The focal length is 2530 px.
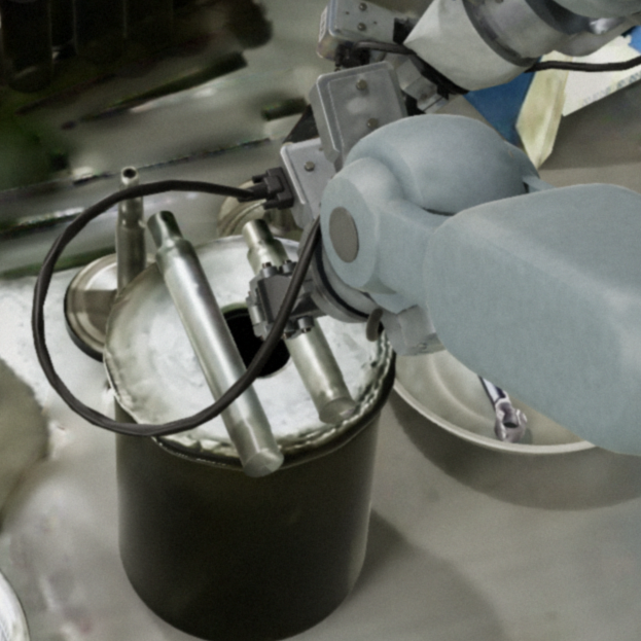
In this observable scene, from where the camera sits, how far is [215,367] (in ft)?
4.767

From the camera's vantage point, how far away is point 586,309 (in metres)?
1.006

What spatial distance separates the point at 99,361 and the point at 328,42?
10.81 inches

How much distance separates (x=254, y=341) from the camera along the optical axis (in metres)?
1.534

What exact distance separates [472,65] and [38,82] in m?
0.394

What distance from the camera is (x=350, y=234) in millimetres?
1163

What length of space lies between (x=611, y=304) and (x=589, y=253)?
0.042 metres

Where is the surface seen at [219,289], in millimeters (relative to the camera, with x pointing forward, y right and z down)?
(1518, -60, -19)

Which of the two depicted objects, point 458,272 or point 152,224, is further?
point 152,224

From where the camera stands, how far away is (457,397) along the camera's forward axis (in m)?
1.737

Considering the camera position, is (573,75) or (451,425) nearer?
(451,425)

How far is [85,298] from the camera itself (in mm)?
1764

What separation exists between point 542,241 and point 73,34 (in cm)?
95.2

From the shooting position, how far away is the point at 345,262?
117.7 centimetres

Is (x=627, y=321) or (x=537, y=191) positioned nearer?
(x=627, y=321)

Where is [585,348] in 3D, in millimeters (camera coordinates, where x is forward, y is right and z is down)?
(1009, 106, 11)

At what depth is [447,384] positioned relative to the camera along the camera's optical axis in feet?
5.722

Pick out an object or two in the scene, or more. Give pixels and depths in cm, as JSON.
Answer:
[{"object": "long steel rod", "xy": [202, 301], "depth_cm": 148.1}, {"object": "connecting rod", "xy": [501, 431], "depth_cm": 170.8}]
